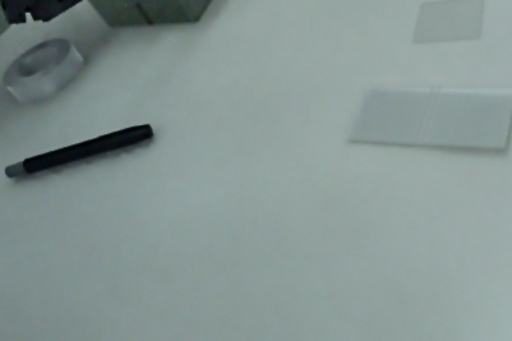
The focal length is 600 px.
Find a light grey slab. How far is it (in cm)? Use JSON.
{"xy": [475, 118], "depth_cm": 37.9}
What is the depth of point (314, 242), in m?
0.357
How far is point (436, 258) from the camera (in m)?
0.328
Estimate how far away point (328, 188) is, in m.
0.383
